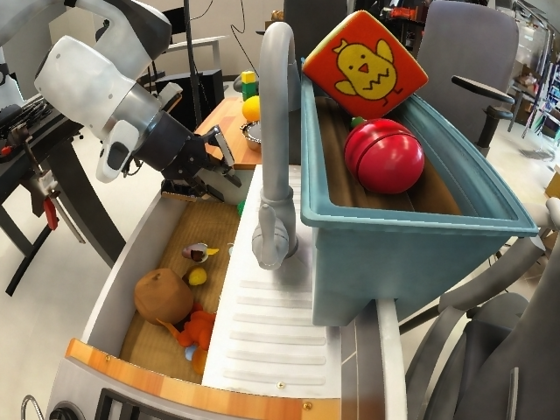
If I'm looking through this camera, how far away is the colorful cube at (357, 80)? Give it in centimetres. Digits only. -> 16.7
Which is the more faraway one, the grey faucet spout at (272, 70) or the red toy at (388, 161)? -> grey faucet spout
Given the brown round food at (156, 294) and the grey faucet lever at (270, 232), return the one closer to the camera. -> grey faucet lever
Roughly how far is the colorful cube at (357, 80) from the grey faucet lever at (270, 232) in the actual scene? Give it in centimetres. Digits only. -> 13.9
